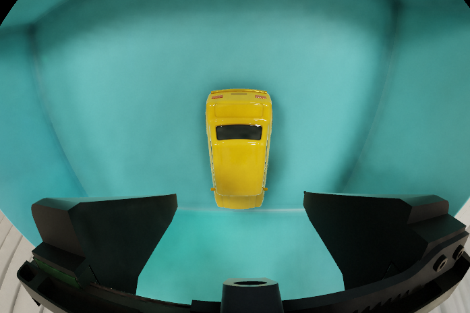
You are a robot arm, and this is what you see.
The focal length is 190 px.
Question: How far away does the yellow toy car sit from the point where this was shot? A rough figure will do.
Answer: Roughly 5 in from the viewpoint.

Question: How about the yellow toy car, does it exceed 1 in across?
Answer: yep

